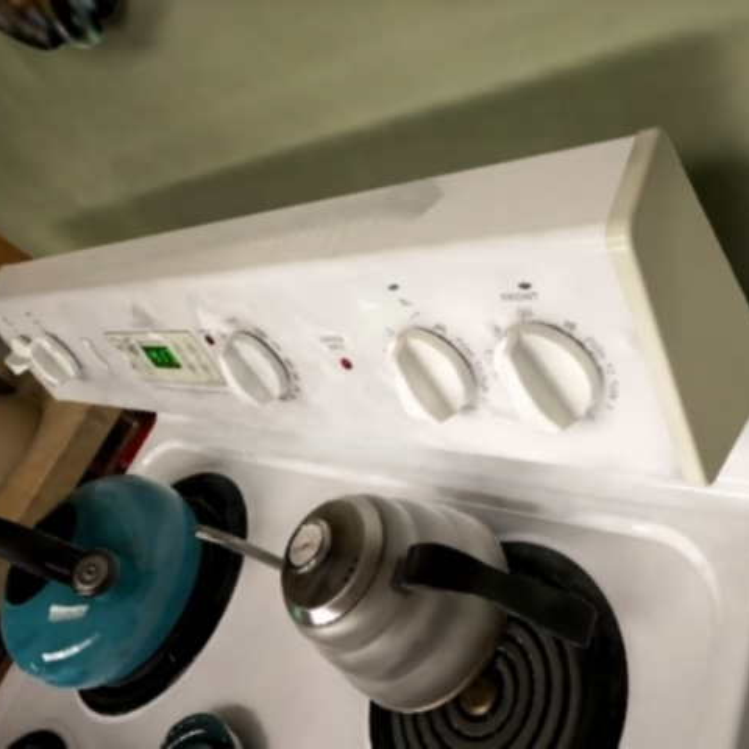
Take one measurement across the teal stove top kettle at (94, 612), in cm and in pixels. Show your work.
Physical size ≈ 17.5 cm
Edge pixels: (69, 493), (109, 682)
Size in the image = √((109 - 69)² + (682 - 493)²) = 193 px
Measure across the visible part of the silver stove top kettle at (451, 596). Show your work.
Physical size ≈ 13.0 cm
Edge pixels: (373, 700), (495, 538)
Size in the image = √((495 - 373)² + (700 - 538)²) = 203 px
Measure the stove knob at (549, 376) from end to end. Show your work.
Physical size ≈ 5.2 cm
Edge pixels: (520, 323), (574, 422)
Size in the image = √((574 - 520)² + (422 - 323)²) = 113 px
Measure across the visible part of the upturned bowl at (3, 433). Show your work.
Physical size ≈ 14.7 cm
Edge pixels: (0, 395), (0, 485)
Size in the image = 485 - 395 = 90 px
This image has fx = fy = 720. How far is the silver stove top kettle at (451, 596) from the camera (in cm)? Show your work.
Distance = focal length · physical size / size in the image = 720 · 13.0 / 203 = 46.1 cm
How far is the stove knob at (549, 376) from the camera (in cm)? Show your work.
Distance = focal length · physical size / size in the image = 720 · 5.2 / 113 = 33.1 cm
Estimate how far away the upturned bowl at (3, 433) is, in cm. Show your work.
Distance = focal length · physical size / size in the image = 720 · 14.7 / 90 = 117.6 cm
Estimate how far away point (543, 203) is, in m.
0.30
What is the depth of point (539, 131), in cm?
42.1
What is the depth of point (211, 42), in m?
0.46
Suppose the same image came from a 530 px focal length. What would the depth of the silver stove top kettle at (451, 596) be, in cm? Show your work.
Distance = focal length · physical size / size in the image = 530 · 13.0 / 203 = 33.9 cm
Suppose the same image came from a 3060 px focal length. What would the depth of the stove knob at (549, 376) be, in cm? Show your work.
Distance = focal length · physical size / size in the image = 3060 · 5.2 / 113 = 140.8 cm
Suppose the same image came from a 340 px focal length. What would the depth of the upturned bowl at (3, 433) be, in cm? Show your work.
Distance = focal length · physical size / size in the image = 340 · 14.7 / 90 = 55.5 cm
